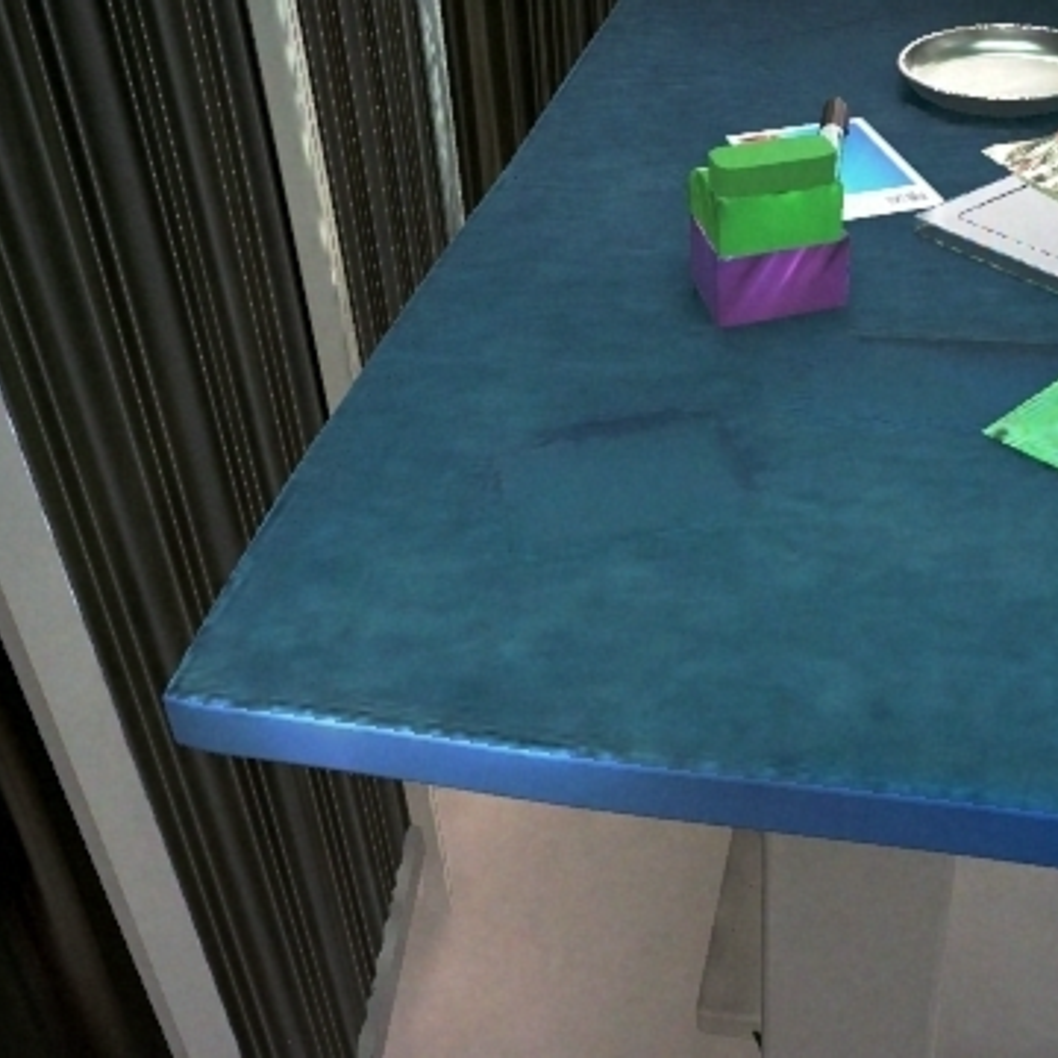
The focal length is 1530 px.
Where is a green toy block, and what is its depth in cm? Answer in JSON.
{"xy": [774, 210], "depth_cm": 72.9}
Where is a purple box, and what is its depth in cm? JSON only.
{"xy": [824, 274], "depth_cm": 75.7}
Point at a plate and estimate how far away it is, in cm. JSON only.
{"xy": [988, 63], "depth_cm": 102.8}
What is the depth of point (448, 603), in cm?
60.0
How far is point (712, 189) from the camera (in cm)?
73.4
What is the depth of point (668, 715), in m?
0.540
